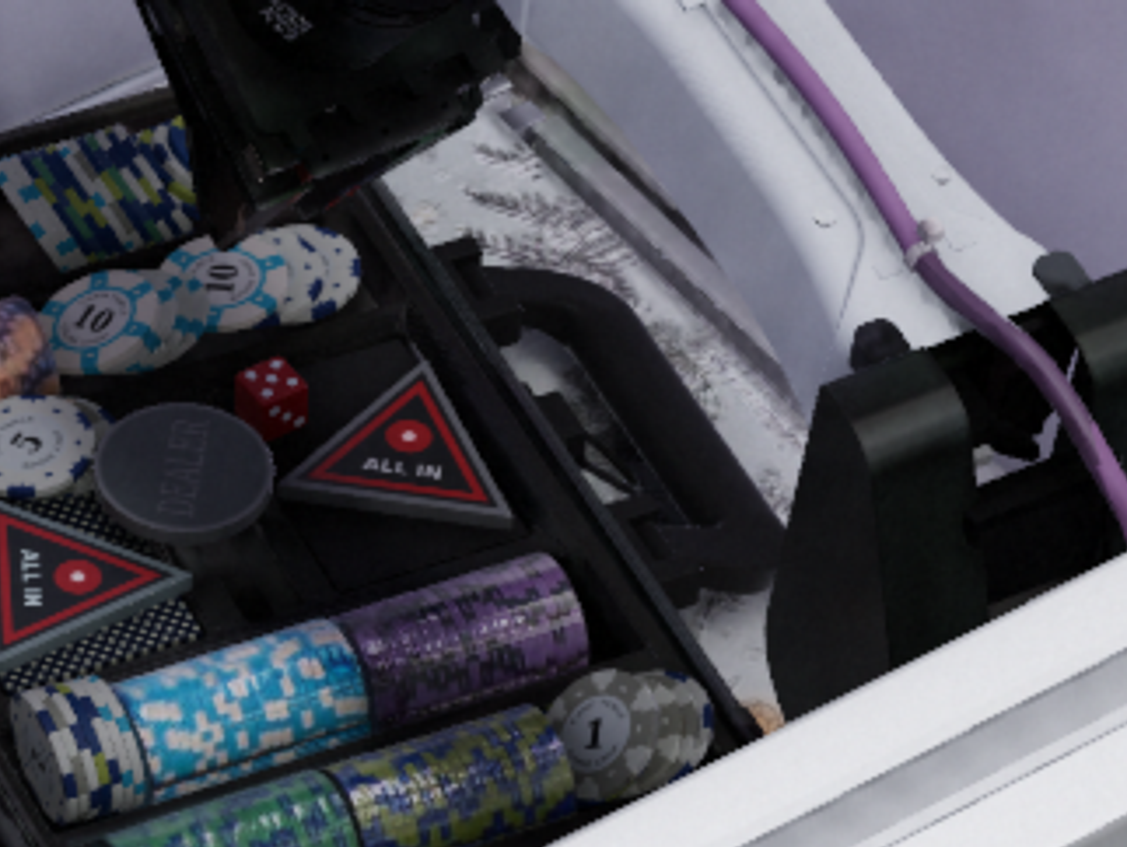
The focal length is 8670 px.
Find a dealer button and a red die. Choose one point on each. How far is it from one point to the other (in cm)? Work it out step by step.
Dealer button: pixel (204, 470), depth ~ 254.1 cm
Red die: pixel (257, 393), depth ~ 256.2 cm
Offset in the image plane ~ 2.8 cm
Depth offset = 256.2 - 254.1 = 2.1 cm
Distance = sqrt(offset in the image plane**2 + depth offset**2) = sqrt(2.8**2 + 2.1**2) = 3.5 cm
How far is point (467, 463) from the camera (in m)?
2.561
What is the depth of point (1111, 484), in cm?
208.8
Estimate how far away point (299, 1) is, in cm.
232.5
